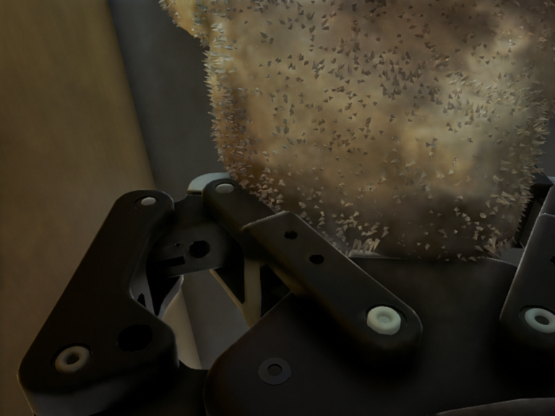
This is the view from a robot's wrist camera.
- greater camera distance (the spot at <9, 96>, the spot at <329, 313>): the spot at <9, 96>
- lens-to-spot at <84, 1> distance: 16.1 centimetres
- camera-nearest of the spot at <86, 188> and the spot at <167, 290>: the spot at <167, 290>
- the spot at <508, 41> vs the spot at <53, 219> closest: the spot at <508, 41>
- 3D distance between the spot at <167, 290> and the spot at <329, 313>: 5.4 centimetres
